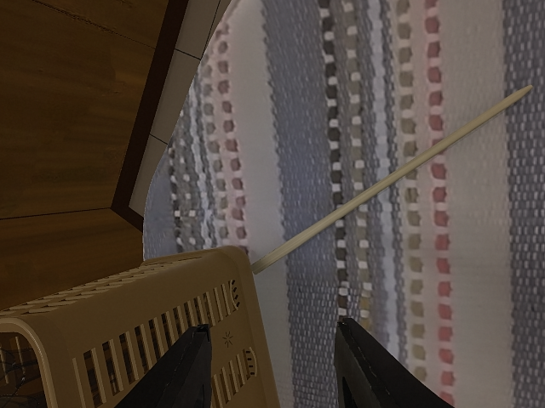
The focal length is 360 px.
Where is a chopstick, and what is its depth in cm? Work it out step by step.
Location: (420, 160)
Edges: (252, 270), (531, 85)
Apparent size = √((531 - 252)² + (270 - 85)²) = 335 px
Physical size ≈ 19.3 cm
Distance = focal length · physical size / apparent size = 360 · 19.3 / 335 = 20.7 cm
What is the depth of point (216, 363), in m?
0.21
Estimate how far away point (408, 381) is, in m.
0.06
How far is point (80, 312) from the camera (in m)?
0.15
